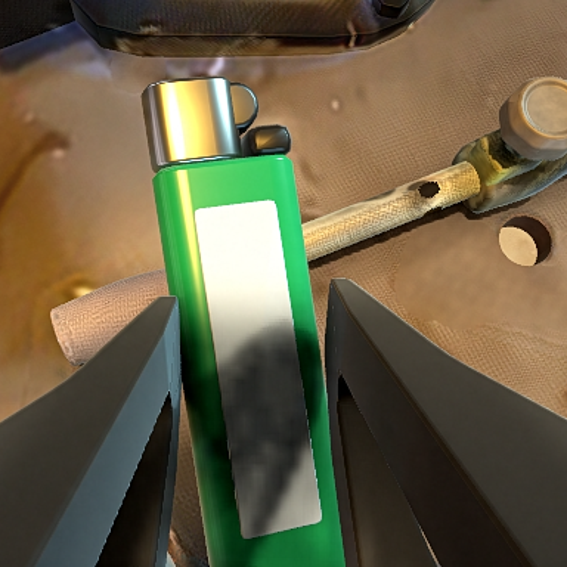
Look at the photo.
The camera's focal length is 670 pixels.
<question>How far forward along the gripper's pointing direction does the gas torch @ (486, 176) sit relative to the gripper's fingertips? Round it.</question>
<answer>about 14cm</answer>
<question>Where is the gas torch @ (486, 176) left-right relative to the gripper fingers, and how far? Round it.</question>
<answer>9cm right</answer>
